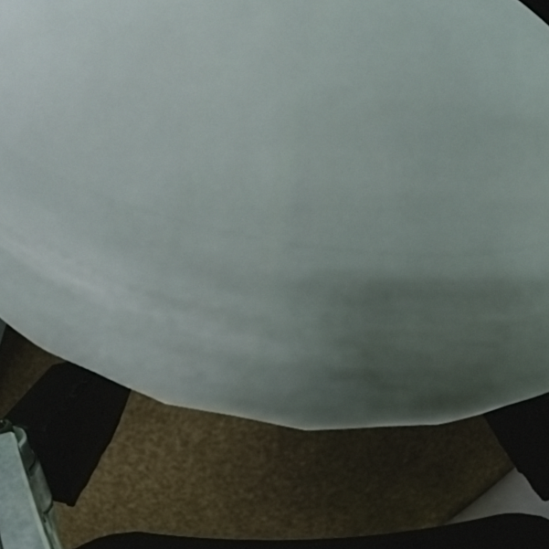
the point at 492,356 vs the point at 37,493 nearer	The point at 492,356.
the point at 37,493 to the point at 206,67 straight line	7.5 cm.
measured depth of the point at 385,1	4.4 cm.
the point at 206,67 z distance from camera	4.1 cm.
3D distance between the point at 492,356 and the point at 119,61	5.2 cm.
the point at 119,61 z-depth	4.1 cm.
